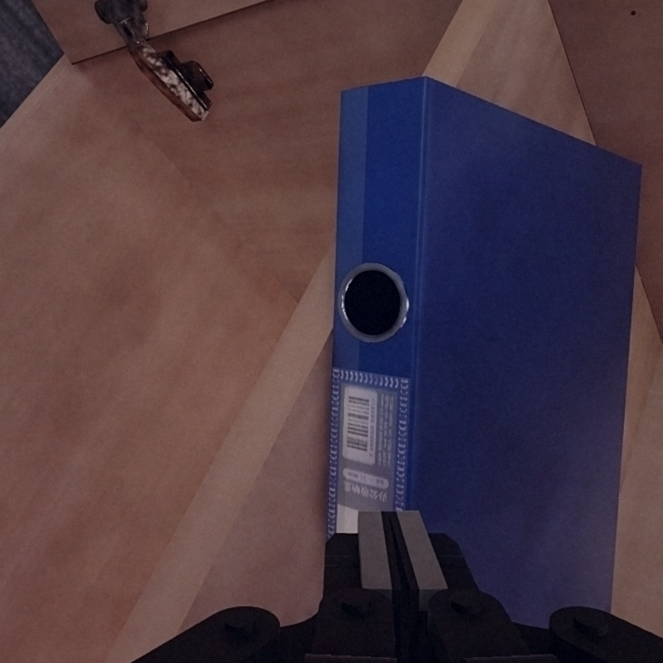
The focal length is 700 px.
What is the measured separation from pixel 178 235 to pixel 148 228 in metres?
0.037

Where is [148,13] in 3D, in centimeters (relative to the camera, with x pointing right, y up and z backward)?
(-14.0, 24.3, -53.2)

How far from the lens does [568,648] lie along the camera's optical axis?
0.104 metres

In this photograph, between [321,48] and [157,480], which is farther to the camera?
[157,480]

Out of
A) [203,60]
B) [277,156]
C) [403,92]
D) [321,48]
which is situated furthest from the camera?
[277,156]

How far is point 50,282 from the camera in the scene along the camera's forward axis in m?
0.631

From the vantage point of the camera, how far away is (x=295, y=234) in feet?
2.415

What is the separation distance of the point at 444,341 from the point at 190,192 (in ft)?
1.772

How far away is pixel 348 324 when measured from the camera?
261 mm

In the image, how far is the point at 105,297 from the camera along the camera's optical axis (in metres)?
0.674

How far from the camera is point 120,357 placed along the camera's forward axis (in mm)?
692

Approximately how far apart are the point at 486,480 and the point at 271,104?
0.388 metres

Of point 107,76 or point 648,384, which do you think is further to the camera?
point 107,76

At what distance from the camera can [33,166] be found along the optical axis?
2.002 ft

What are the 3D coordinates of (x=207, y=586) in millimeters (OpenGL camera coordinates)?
(-41, -84, -232)

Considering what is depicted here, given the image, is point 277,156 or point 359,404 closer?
point 359,404

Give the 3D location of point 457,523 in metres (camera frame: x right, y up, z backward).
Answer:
(0.050, -0.076, -0.278)

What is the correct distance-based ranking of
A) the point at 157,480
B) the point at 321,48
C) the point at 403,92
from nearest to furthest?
the point at 403,92 < the point at 321,48 < the point at 157,480

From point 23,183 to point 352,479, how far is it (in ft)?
1.558

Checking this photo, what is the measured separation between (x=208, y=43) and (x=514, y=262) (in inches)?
14.01

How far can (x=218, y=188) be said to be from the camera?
2.373 ft

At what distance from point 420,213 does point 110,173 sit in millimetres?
503

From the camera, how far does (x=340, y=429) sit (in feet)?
0.875
